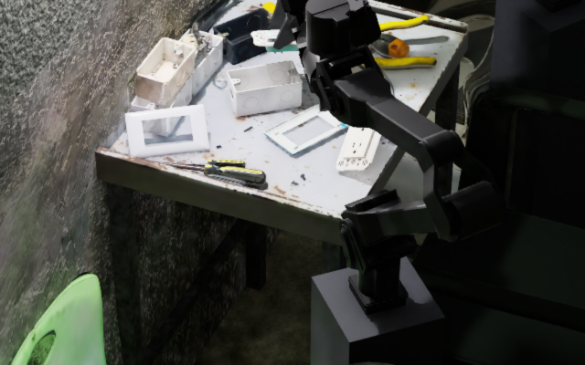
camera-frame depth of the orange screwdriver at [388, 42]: 10.1ft.
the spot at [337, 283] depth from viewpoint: 8.8ft.
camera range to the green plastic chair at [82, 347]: 9.5ft.
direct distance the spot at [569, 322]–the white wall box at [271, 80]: 2.1ft.
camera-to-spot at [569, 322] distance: 8.9ft.
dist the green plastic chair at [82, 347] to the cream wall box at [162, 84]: 1.3ft.
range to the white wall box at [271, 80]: 9.9ft.
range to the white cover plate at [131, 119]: 9.5ft.
